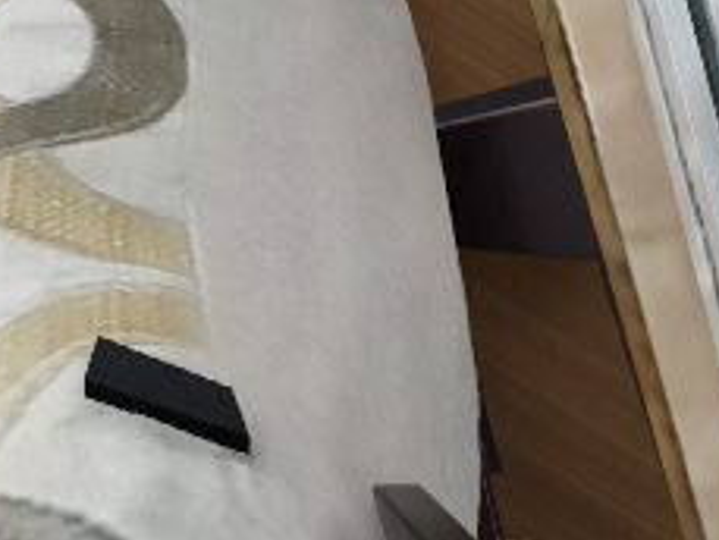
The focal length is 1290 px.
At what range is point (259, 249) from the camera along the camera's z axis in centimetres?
22.1

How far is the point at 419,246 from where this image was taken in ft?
0.993

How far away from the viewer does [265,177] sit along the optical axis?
0.249 m

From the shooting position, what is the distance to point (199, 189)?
0.748 ft

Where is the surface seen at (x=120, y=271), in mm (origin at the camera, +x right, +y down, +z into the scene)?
(-35, 0, 190)

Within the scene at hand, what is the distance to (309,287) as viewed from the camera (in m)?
0.223

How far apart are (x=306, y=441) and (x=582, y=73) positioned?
0.586 m

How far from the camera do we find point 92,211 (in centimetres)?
20.6

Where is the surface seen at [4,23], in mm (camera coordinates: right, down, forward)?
(-77, -54, 274)

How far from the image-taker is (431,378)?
26.0 cm

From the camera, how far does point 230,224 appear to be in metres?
0.223

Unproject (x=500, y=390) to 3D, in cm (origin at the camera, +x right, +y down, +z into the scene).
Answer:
(15.3, 13.5, 150.6)

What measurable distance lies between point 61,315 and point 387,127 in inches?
6.59

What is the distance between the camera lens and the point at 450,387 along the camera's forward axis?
0.285 m
